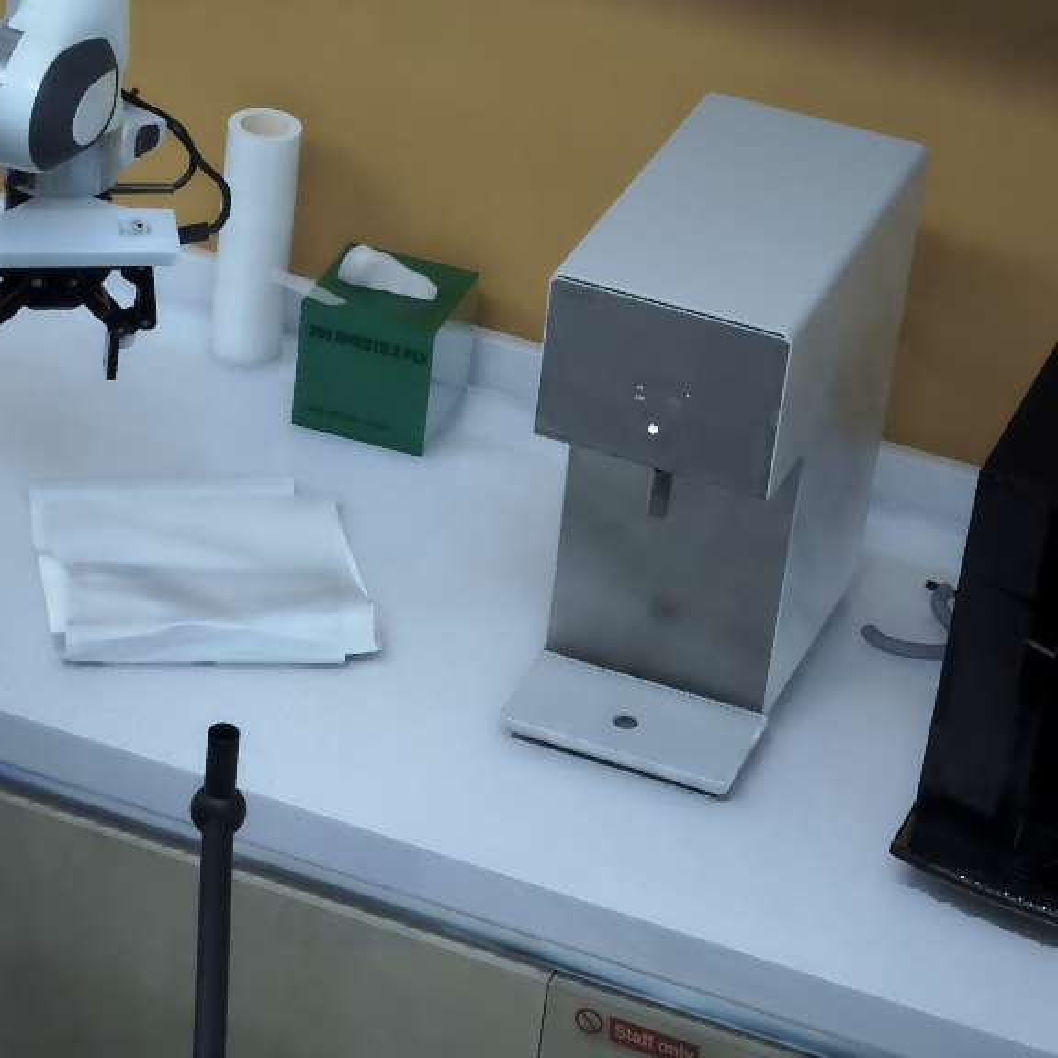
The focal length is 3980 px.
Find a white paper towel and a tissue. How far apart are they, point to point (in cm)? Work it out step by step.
White paper towel: at (107, 579), depth ≈ 303.4 cm
Tissue: at (370, 274), depth ≈ 322.2 cm
Gap across the image ≈ 31.7 cm
Depth gap = 322.2 − 303.4 = 18.8 cm
Distance = √(gap across the image² + depth gap²) = √(31.7² + 18.8²) = 36.9 cm
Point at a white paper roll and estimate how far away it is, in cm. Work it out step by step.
Position in the image: (247, 173)
Edge pixels: (244, 365), (266, 108)
Size in pixels = √((266 − 244)² + (365 − 108)²) = 258 px
Real size ≈ 22.1 cm
Depth = focal length × real size / size in pixels = 3980 × 22.1 / 258 = 340.9 cm
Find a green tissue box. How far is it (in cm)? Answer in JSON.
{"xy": [403, 373], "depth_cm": 320.4}
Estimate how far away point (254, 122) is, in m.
3.26
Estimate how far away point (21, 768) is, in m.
2.92
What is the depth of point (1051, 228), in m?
3.07
